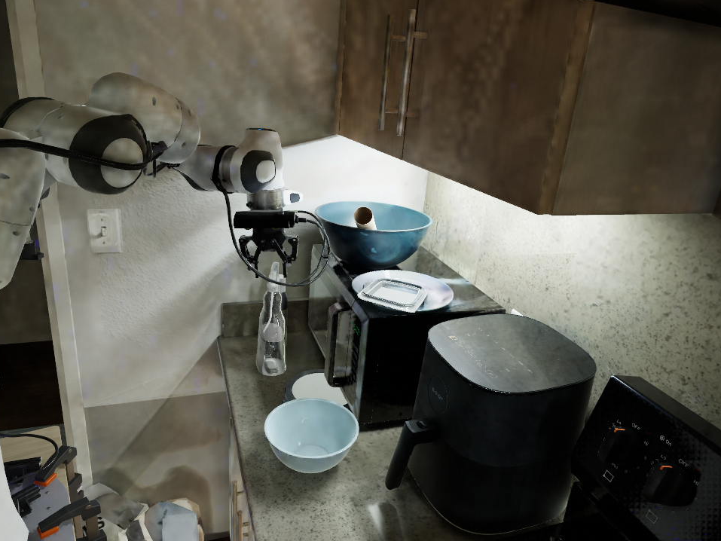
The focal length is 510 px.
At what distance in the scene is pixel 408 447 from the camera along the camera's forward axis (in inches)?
35.39

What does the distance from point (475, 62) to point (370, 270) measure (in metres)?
0.640

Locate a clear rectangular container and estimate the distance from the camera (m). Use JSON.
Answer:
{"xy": [371, 293], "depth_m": 1.088}

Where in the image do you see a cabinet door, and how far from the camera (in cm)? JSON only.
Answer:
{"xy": [509, 30], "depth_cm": 65.4}

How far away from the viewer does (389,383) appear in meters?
1.099

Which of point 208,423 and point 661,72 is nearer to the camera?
point 661,72

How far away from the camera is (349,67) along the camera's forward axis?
1.232m

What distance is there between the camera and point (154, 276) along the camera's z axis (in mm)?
1356

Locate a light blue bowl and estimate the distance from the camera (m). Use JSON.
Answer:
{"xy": [319, 423], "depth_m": 1.087}

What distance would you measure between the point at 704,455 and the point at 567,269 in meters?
0.426

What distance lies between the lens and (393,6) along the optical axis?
0.978 m

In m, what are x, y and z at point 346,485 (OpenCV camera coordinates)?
(-0.026, 0.407, 0.977)

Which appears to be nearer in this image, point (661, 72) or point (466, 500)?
point (661, 72)

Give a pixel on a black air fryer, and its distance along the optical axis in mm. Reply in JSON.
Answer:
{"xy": [475, 383], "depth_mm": 809}

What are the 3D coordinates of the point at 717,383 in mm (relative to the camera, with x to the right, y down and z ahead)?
(500, 158, 727)

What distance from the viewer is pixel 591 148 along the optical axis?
2.010ft

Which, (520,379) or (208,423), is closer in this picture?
(520,379)

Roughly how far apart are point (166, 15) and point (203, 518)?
4.902 feet

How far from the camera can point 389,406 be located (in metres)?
1.121

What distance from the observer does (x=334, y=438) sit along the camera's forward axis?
1.065 meters

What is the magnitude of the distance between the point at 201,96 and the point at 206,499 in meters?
1.247
